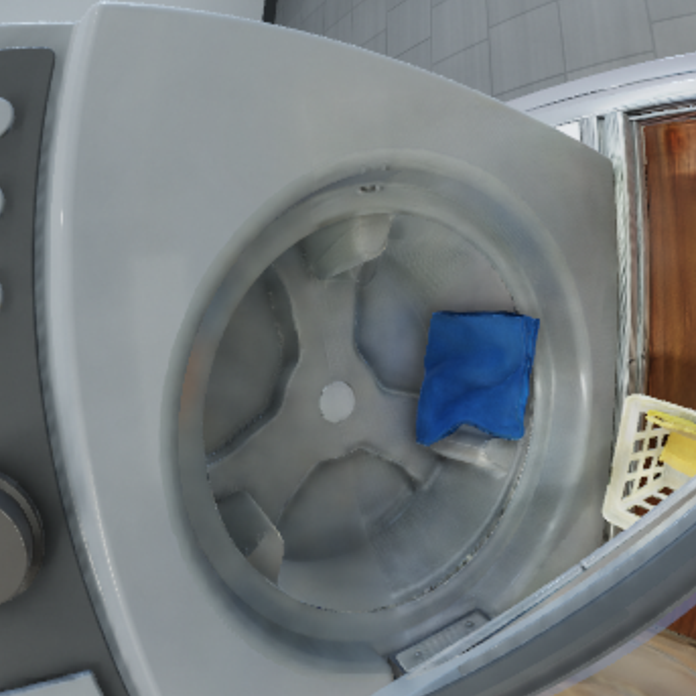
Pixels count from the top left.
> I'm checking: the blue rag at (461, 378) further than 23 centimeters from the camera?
yes
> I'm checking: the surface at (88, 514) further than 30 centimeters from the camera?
no
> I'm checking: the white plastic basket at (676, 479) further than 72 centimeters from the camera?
no
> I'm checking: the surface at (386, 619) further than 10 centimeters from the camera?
yes
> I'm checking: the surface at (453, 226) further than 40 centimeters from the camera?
no
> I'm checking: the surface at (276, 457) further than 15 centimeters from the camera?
yes
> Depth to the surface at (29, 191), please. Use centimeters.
14.2 centimeters
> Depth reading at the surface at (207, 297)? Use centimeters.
16.8 centimeters
